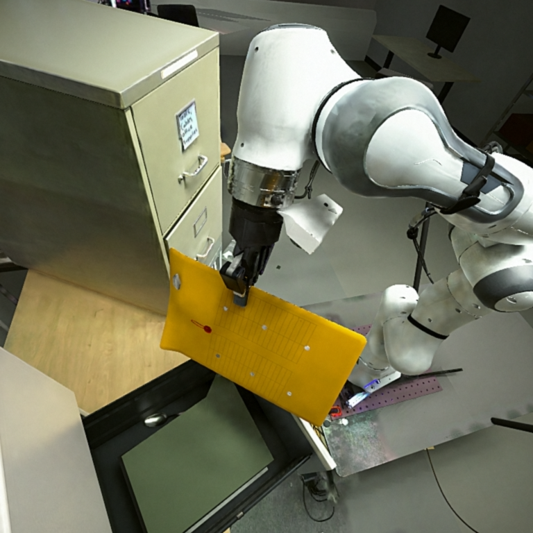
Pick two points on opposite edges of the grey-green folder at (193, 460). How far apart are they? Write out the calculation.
Real size ≈ 21.3 cm
Endpoints: (165, 425), (224, 499)
Apparent size = √((224 − 165)² + (499 − 425)²) = 95 px
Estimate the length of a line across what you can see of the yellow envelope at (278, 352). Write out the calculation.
Real size ≈ 34.8 cm
Endpoints: (168, 302), (344, 383)
Apparent size = √((344 − 168)² + (383 − 302)²) = 194 px
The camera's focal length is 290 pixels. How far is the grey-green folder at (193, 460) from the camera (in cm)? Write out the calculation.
Distance = focal length × real size ÷ apparent size = 290 × 21.3 ÷ 95 = 65.0 cm
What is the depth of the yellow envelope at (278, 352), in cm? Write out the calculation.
Distance = focal length × real size ÷ apparent size = 290 × 34.8 ÷ 194 = 52.0 cm
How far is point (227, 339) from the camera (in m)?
0.52
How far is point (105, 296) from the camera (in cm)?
106.9
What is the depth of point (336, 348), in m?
0.43
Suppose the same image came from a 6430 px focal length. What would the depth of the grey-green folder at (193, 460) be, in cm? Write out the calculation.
Distance = focal length × real size ÷ apparent size = 6430 × 21.3 ÷ 95 = 1441.7 cm
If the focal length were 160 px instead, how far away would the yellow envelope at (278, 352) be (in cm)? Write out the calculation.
Distance = focal length × real size ÷ apparent size = 160 × 34.8 ÷ 194 = 28.7 cm
